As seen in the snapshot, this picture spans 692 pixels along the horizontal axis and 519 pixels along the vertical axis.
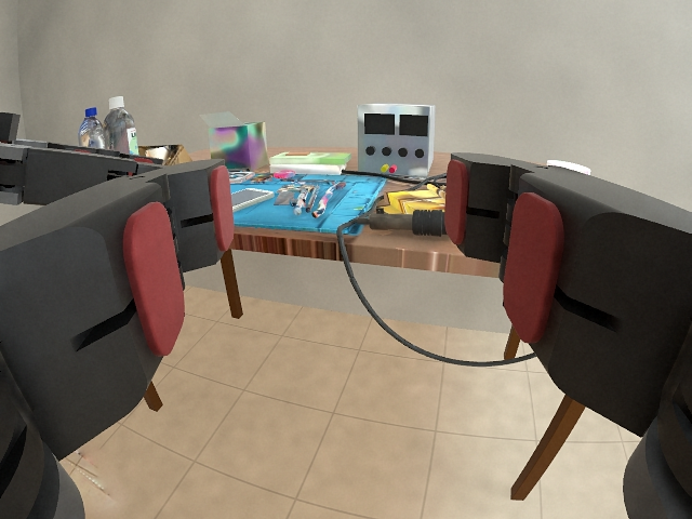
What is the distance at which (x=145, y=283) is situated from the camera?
0.218ft

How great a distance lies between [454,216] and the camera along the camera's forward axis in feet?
0.470

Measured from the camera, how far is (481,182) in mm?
125

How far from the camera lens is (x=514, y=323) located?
85 mm

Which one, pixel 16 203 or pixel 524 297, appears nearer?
pixel 524 297

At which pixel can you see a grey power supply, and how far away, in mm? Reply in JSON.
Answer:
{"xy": [401, 144], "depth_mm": 728}

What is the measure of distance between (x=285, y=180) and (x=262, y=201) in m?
0.137

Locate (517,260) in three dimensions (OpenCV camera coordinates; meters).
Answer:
(0.044, 0.000, 0.085)

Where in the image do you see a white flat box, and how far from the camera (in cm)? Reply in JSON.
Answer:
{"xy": [325, 169], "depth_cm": 75.6}

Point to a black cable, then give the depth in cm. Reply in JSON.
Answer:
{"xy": [514, 361], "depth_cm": 41.8}

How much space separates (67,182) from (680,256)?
0.309 meters

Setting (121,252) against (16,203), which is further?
(16,203)

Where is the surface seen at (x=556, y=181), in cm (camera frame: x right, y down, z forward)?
(5.2, -2.0, 7.8)

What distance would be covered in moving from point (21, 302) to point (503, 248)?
0.143m

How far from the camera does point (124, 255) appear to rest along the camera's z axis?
61 millimetres

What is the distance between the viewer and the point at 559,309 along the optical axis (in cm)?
6.5

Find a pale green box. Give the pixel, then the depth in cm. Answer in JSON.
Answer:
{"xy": [307, 159], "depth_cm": 76.2}

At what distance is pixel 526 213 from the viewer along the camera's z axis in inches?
3.10

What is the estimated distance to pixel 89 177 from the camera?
213mm

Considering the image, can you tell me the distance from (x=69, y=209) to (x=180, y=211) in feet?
0.195
